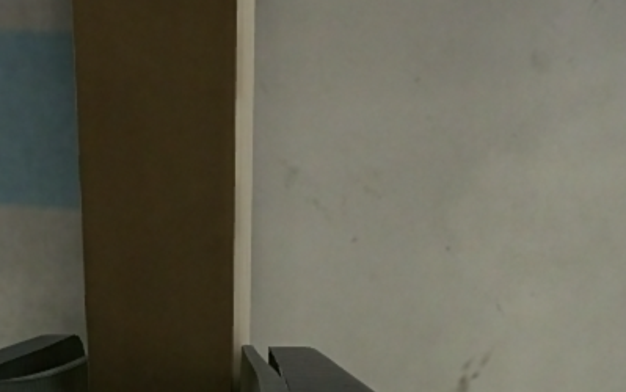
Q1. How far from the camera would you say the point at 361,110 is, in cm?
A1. 21.0

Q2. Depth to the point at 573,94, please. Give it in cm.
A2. 21.0

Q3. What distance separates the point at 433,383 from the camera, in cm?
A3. 23.2

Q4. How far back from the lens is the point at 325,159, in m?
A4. 0.213

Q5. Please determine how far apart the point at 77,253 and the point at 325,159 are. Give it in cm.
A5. 10.7

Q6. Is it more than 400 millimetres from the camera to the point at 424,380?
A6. no

